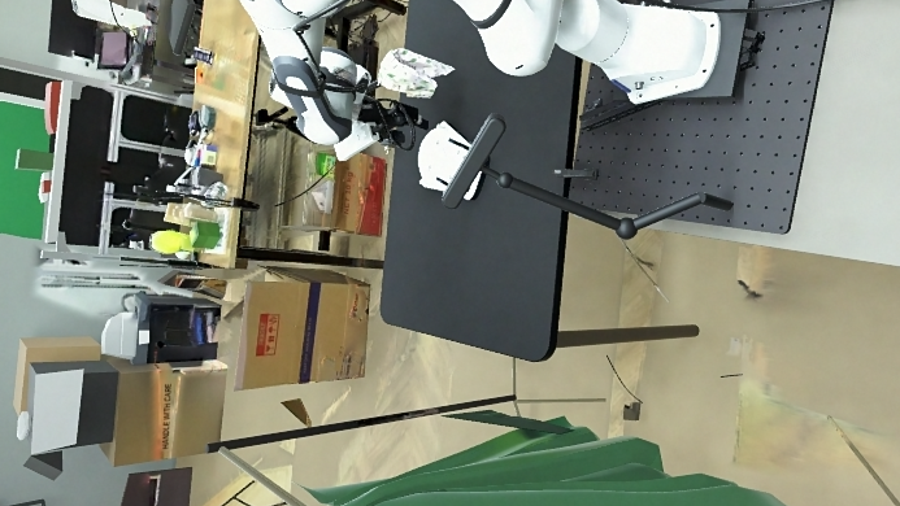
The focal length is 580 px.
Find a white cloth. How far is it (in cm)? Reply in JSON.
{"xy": [400, 65], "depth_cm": 140.1}
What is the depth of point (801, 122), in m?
0.96
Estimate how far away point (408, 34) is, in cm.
179.9
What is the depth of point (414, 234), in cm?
169.8
